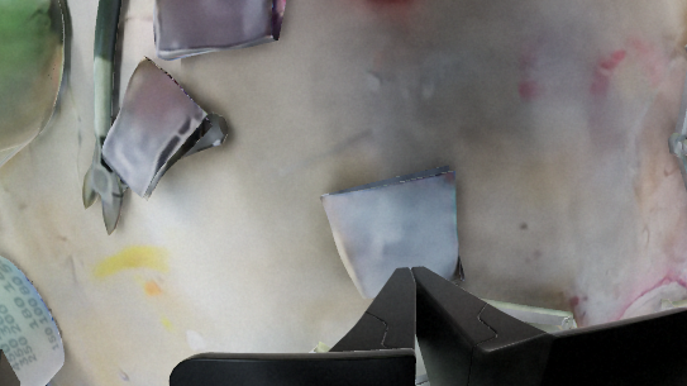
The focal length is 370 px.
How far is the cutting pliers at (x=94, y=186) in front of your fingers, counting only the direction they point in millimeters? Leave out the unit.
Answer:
57
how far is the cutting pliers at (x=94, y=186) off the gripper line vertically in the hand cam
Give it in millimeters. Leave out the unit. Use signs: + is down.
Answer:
-22
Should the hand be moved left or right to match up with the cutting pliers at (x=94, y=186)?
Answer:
left
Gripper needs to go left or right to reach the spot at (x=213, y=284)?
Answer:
left
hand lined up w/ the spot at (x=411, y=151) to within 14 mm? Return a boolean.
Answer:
False
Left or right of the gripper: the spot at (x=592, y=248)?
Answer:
right
